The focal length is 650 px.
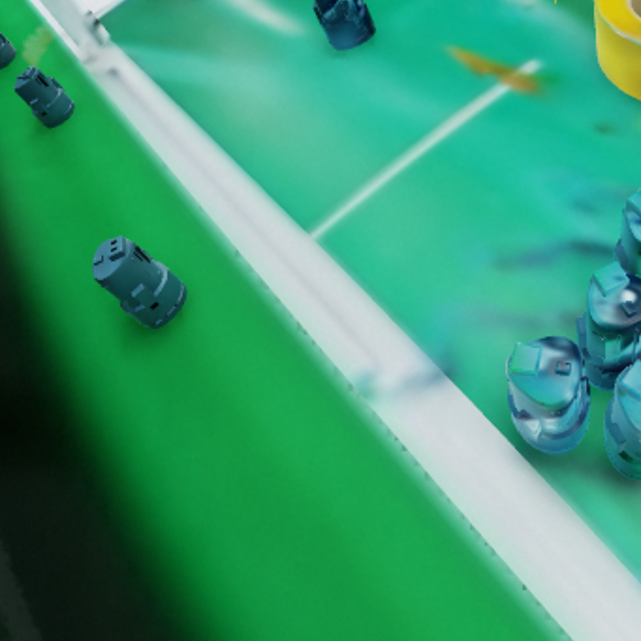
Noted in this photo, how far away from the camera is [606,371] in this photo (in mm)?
313

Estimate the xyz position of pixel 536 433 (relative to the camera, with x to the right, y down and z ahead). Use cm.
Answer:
(10.8, 5.5, 30.7)

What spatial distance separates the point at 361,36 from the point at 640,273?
1.160ft

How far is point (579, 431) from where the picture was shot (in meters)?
0.31

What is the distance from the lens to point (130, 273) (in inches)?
17.38

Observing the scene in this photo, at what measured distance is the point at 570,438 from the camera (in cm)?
31.0

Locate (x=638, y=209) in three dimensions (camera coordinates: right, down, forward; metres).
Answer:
(0.158, -0.060, 0.297)

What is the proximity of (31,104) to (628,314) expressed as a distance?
662mm

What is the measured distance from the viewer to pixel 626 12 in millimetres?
399

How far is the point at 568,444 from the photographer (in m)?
0.32

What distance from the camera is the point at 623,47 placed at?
1.302 feet

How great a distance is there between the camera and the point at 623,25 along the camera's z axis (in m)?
0.39

